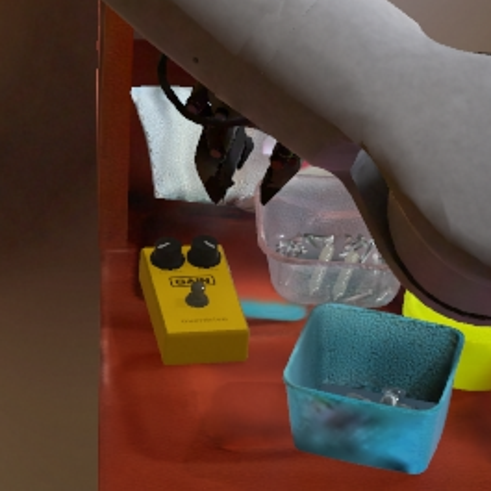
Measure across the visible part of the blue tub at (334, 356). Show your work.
Actual size ≈ 10.9 cm
Opposite edges: (285, 369), (448, 404)
Size in the image = √((448 - 285)² + (404 - 369)²) = 167 px
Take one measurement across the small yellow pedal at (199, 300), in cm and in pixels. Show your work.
Actual size ≈ 6.1 cm
Opposite edges: (150, 314), (235, 290)
Size in the image = √((235 - 150)² + (314 - 290)²) = 88 px
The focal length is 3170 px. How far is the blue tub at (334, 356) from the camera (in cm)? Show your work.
Distance = focal length · actual size / size in the image = 3170 · 10.9 / 167 = 206.9 cm
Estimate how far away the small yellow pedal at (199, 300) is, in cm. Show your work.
Distance = focal length · actual size / size in the image = 3170 · 6.1 / 88 = 219.7 cm
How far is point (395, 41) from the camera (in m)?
1.60
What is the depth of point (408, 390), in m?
2.15
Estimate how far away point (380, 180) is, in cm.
165.9
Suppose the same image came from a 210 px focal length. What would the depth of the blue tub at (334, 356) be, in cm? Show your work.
Distance = focal length · actual size / size in the image = 210 · 10.9 / 167 = 13.7 cm
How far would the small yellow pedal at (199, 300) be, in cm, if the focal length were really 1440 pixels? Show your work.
Distance = focal length · actual size / size in the image = 1440 · 6.1 / 88 = 99.8 cm
